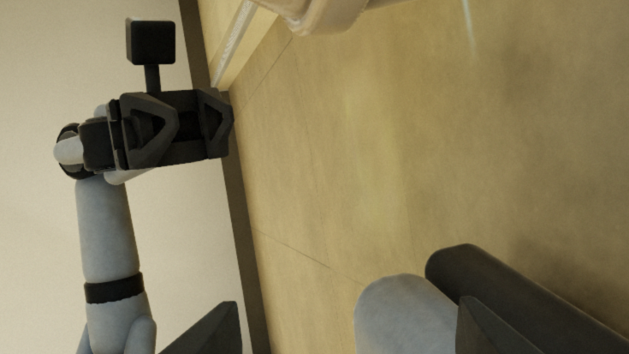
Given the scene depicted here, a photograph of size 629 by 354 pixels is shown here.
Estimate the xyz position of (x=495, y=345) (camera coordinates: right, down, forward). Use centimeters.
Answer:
(2.8, 2.6, 8.6)

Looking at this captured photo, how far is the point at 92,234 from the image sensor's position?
64.6cm

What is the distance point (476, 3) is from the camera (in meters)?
0.574

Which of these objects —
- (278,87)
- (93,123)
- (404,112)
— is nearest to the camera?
(93,123)

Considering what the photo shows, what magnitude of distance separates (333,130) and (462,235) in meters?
0.552

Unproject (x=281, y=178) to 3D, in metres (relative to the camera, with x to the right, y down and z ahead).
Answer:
(-0.109, 0.006, 1.914)

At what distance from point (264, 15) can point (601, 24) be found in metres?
1.225

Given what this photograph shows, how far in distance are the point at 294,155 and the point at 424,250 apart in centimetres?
86.7

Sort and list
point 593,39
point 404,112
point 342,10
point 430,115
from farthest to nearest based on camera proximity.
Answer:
point 404,112 > point 430,115 > point 593,39 > point 342,10

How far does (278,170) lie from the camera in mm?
1954

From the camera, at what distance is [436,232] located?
76.5cm

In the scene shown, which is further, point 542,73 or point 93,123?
point 93,123

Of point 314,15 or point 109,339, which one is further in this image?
point 109,339

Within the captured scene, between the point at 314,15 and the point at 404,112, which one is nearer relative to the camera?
the point at 314,15

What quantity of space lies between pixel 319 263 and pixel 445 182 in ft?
2.874

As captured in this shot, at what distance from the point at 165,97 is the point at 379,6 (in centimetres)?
31.1

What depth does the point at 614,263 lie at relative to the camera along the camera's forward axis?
437 mm

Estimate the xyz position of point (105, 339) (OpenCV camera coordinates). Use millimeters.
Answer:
(-232, 182, 648)

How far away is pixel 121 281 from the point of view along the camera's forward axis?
0.651 m

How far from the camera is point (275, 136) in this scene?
6.224ft

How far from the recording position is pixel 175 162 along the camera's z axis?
0.528 meters

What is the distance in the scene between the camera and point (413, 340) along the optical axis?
420mm

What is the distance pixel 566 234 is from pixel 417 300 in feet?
0.501
